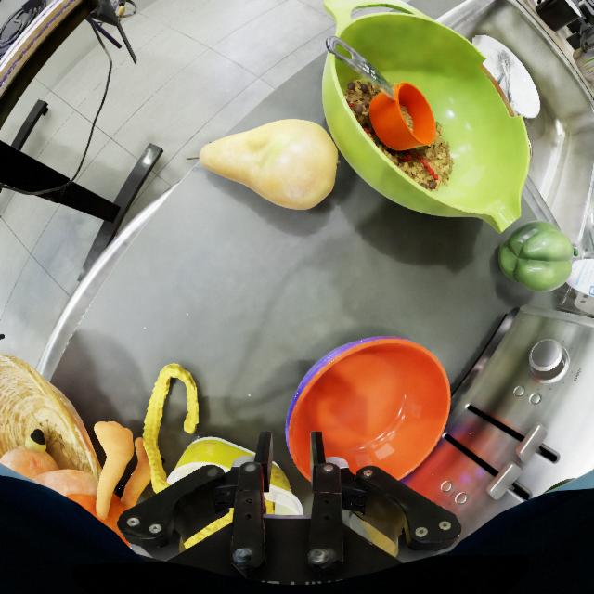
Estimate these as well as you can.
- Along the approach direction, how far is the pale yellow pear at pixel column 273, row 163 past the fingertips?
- 1.4 centimetres
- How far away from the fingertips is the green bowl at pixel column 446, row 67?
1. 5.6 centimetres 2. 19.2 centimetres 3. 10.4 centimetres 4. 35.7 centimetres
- 4. 35.7 centimetres
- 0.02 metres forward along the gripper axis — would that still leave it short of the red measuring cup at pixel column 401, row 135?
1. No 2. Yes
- 2. Yes
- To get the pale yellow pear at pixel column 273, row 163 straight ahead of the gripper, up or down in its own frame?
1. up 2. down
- 1. up
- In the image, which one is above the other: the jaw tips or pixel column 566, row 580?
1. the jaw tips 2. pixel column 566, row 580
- 1. the jaw tips
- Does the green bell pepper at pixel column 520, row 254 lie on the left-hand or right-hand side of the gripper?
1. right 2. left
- 1. right
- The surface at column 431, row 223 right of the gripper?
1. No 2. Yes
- 2. Yes
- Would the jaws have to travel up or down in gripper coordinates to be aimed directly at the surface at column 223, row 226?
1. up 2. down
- 1. up
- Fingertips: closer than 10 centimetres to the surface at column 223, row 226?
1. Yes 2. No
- 2. No
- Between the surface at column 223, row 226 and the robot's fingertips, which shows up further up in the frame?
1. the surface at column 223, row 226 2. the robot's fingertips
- 1. the surface at column 223, row 226
